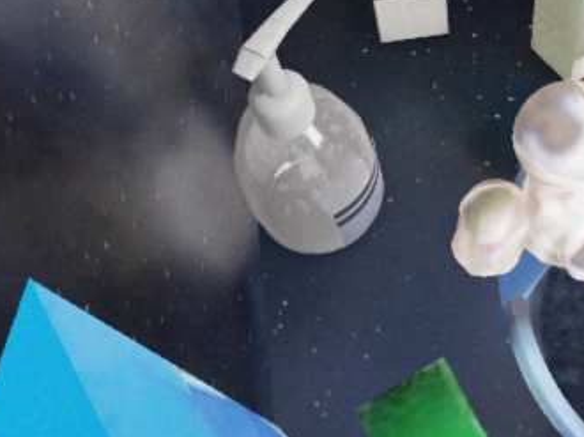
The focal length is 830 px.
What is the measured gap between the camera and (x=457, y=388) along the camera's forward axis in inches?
12.60

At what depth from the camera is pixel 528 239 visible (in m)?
0.29

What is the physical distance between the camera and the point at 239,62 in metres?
0.38

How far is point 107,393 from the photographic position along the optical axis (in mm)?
114

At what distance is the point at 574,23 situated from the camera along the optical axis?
46.8cm

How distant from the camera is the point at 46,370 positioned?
0.11 meters

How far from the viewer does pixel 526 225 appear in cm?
27.7

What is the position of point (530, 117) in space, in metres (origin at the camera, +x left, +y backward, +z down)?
(-0.071, -0.242, -0.030)

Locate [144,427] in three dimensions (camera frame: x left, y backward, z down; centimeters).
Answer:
(2.0, -12.1, 2.9)

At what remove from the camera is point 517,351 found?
31.6 centimetres
